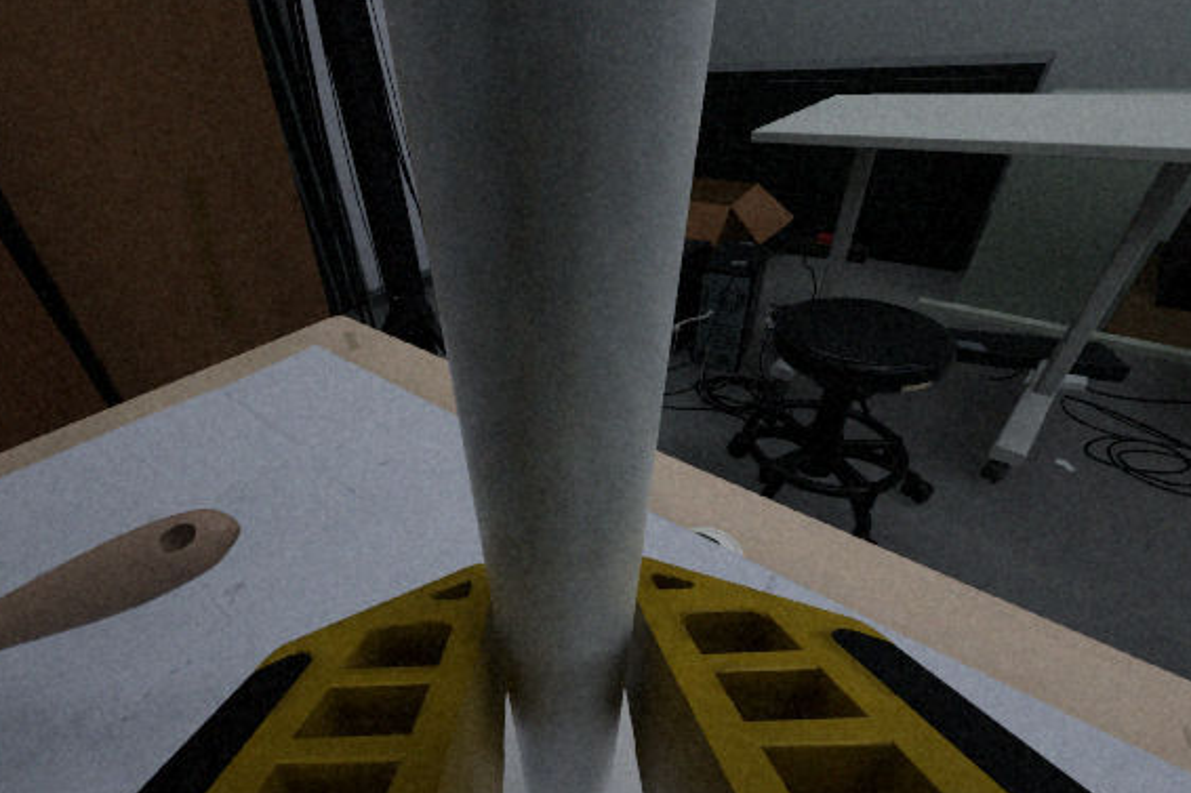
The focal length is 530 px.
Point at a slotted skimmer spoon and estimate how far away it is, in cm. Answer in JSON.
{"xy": [158, 566], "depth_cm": 16.0}
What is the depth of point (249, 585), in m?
0.385
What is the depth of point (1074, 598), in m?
1.037
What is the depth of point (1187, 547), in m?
1.106
